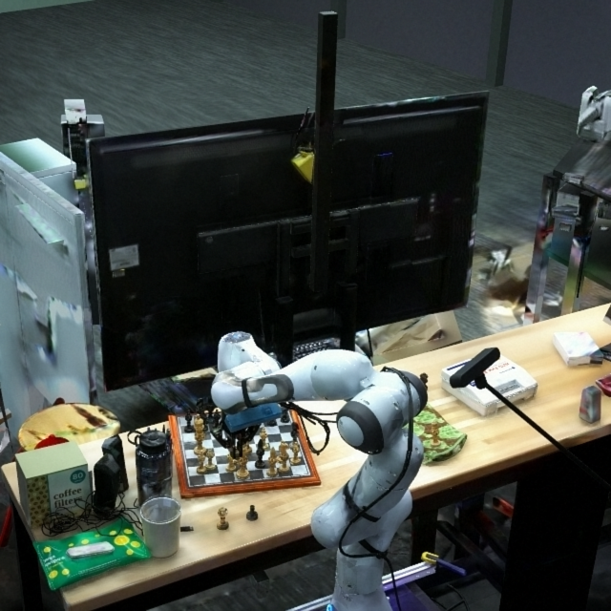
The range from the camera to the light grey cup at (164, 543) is 252 centimeters.
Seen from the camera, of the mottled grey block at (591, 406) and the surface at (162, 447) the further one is the mottled grey block at (591, 406).
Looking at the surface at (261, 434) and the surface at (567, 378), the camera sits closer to the surface at (261, 434).
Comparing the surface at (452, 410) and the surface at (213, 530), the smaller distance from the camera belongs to the surface at (213, 530).
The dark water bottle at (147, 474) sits 265 centimeters from the camera.
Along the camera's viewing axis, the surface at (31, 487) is 258 centimeters out.
